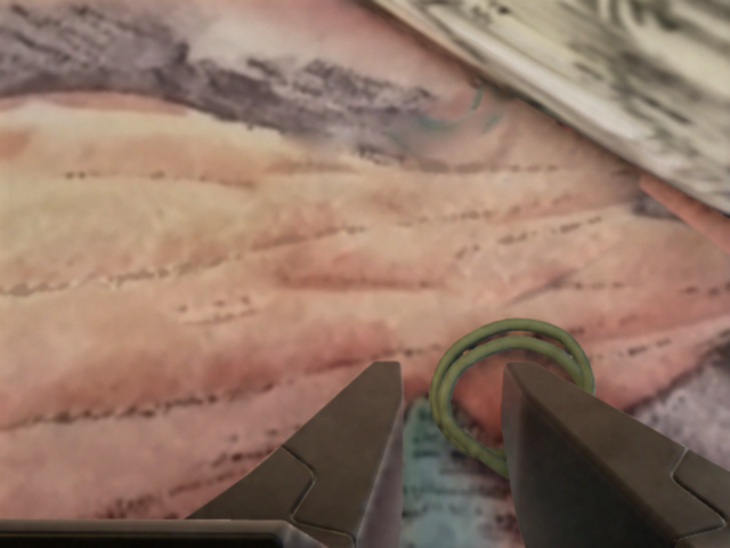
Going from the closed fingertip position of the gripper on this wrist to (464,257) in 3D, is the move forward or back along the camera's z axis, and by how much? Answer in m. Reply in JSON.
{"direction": "forward", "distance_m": 0.020}

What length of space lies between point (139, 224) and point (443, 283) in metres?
0.055

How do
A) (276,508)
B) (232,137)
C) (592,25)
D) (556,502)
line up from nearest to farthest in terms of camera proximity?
(276,508)
(556,502)
(592,25)
(232,137)

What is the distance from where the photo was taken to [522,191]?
133 millimetres

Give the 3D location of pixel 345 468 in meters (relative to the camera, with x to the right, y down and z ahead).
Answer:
(-0.002, 0.018, 0.070)

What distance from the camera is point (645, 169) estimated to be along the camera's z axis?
133 millimetres

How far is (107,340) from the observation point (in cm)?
12.7

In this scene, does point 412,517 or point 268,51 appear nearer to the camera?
point 412,517

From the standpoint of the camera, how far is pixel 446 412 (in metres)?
0.119

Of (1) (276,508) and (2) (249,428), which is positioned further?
(2) (249,428)

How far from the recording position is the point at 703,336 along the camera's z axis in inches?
4.97

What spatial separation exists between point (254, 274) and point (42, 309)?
0.121ft

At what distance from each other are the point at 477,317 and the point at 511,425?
0.030 meters

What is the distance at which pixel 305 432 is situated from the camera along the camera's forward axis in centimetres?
7.9

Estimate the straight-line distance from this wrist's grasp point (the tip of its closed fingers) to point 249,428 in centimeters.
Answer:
3.5

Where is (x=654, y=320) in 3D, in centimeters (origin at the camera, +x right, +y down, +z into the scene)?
(4.9, 0.8, 12.7)

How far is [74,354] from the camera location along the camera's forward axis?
0.416ft

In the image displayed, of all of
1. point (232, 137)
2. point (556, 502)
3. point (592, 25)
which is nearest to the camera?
point (556, 502)

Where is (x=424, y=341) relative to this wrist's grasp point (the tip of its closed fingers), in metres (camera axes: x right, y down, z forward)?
(-0.002, -0.007, 0.017)

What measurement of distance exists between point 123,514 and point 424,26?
0.099 meters

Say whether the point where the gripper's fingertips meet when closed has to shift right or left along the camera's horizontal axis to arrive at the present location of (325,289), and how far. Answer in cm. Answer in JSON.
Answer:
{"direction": "left", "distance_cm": 1.9}

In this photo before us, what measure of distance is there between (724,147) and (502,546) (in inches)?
2.82

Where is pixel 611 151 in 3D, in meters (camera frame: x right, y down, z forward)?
(0.044, -0.022, 0.134)

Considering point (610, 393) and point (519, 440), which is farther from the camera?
point (610, 393)

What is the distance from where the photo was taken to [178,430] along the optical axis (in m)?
0.123

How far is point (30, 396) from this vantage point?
12.5 centimetres

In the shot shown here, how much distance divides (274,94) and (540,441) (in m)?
0.083
